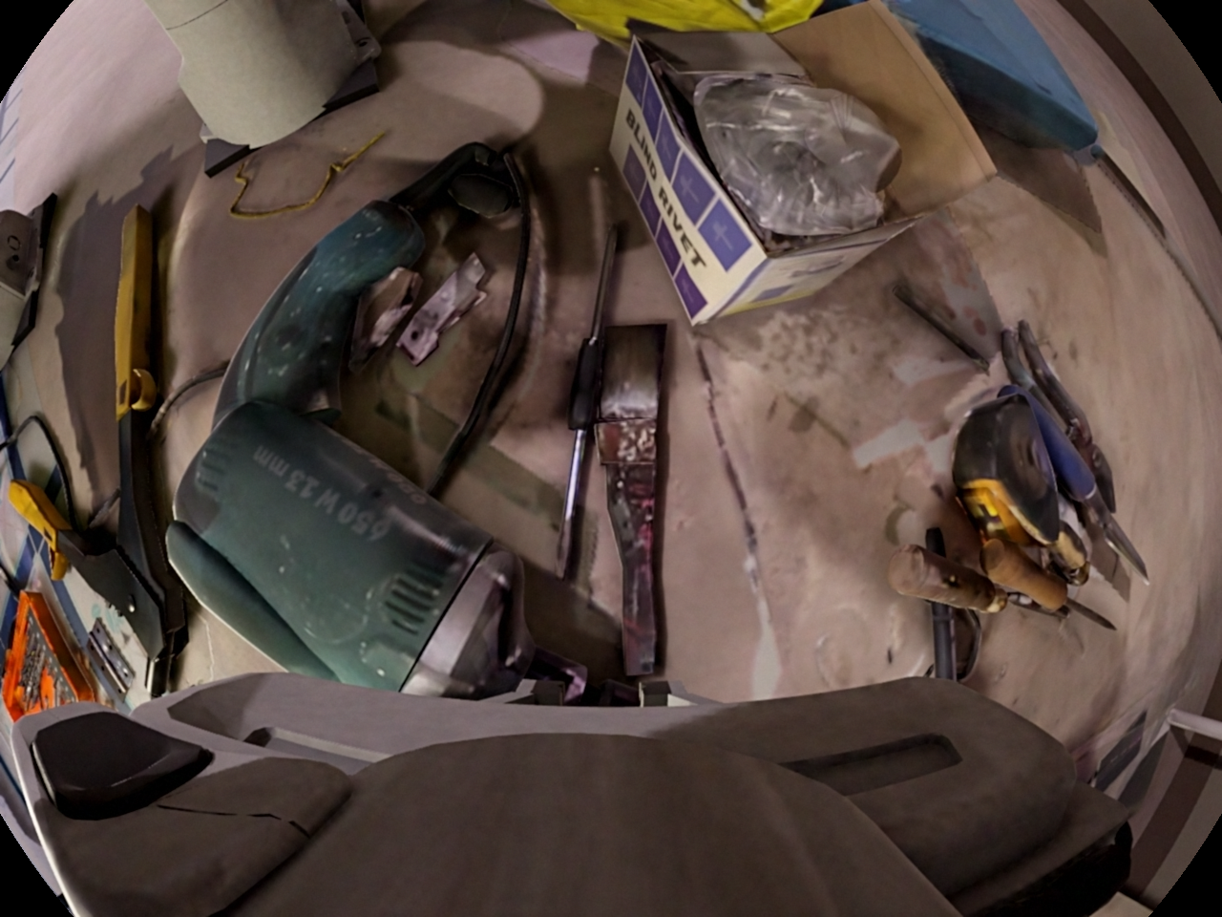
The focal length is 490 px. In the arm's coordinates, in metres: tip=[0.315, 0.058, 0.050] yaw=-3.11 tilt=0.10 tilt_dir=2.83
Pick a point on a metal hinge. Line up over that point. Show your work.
Metal hinge: pixel (100, 650)
Going straight down, the gripper lands at: (587, 624)
Gap right in the picture ≈ -0.418 m
Gap up in the picture ≈ -0.070 m
Picture right, in the arm's axes = (cos(yaw), sin(yaw)) = (cos(-3.11), sin(-3.11)) = (-1.000, -0.032)
Picture up, in the arm's axes = (-sin(yaw), cos(yaw)) = (0.032, -1.000)
Move = gap right * picture right + gap up * picture up = -0.418 * (-1.000, -0.032) + (-0.070) * (0.032, -1.000) = (0.416, 0.083) m
Target = tip + move = (0.315, 0.058) + (0.416, 0.083) = (0.731, 0.141) m
Length of the move = sqrt(0.416^2 + 0.083^2) = 0.424 m
Lined up already (within 0.02 m)? 0.424 >= 0.02, so no
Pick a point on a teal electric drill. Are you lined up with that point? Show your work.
Teal electric drill: pixel (370, 588)
Going straight down, the gripper lands at: (587, 624)
Gap right in the picture ≈ -0.095 m
Gap up in the picture ≈ 0.034 m
Picture right, in the arm's axes = (cos(yaw), sin(yaw)) = (cos(-3.11), sin(-3.11)) = (-1.000, -0.032)
Picture up, in the arm's axes = (-sin(yaw), cos(yaw)) = (0.032, -1.000)
Move = gap right * picture right + gap up * picture up = -0.095 * (-1.000, -0.032) + 0.034 * (0.032, -1.000) = (0.096, -0.031) m
Target = tip + move = (0.315, 0.058) + (0.096, -0.031) = (0.411, 0.027) m
Length of the move = sqrt(0.096^2 + (-0.031)^2) = 0.101 m
Lined up (within 0.02 m)? 0.101 >= 0.02, so no
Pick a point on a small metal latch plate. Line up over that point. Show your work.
Small metal latch plate: pixel (462, 287)
Going straight down, the gripper lands at: (587, 624)
Gap right in the picture ≈ -0.081 m
Gap up in the picture ≈ 0.204 m
Picture right, in the arm's axes = (cos(yaw), sin(yaw)) = (cos(-3.11), sin(-3.11)) = (-1.000, -0.032)
Picture up, in the arm's axes = (-sin(yaw), cos(yaw)) = (0.032, -1.000)
Move = gap right * picture right + gap up * picture up = -0.081 * (-1.000, -0.032) + 0.204 * (0.032, -1.000) = (0.088, -0.201) m
Target = tip + move = (0.315, 0.058) + (0.088, -0.201) = (0.403, -0.143) m
Length of the move = sqrt(0.088^2 + (-0.201)^2) = 0.219 m
Lined up already (within 0.02 m)? 0.219 >= 0.02, so no
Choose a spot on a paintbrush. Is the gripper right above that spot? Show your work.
Paintbrush: pixel (642, 362)
Going straight down, the gripper lands at: (587, 624)
Gap right in the picture ≈ 0.031 m
Gap up in the picture ≈ 0.154 m
Picture right, in the arm's axes = (cos(yaw), sin(yaw)) = (cos(-3.11), sin(-3.11)) = (-1.000, -0.032)
Picture up, in the arm's axes = (-sin(yaw), cos(yaw)) = (0.032, -1.000)
Move = gap right * picture right + gap up * picture up = 0.031 * (-1.000, -0.032) + 0.154 * (0.032, -1.000) = (-0.026, -0.155) m
Target = tip + move = (0.315, 0.058) + (-0.026, -0.155) = (0.289, -0.097) m
Length of the move = sqrt((-0.026)^2 + (-0.155)^2) = 0.157 m
Lined up (within 0.02 m)? 0.157 >= 0.02, so no
